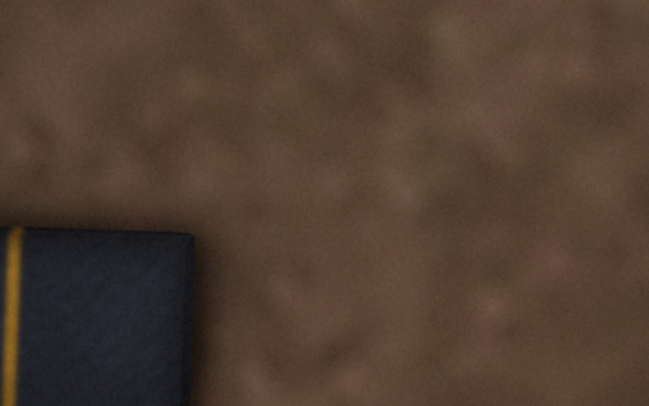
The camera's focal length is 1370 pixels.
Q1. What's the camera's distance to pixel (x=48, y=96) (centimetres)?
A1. 23.5

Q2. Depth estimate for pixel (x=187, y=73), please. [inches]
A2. 9.2

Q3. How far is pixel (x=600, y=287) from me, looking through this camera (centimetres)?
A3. 23.0

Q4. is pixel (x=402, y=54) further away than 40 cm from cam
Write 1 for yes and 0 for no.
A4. 0

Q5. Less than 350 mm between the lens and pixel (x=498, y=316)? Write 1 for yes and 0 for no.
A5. 1

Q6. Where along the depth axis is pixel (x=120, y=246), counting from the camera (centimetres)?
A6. 22.4

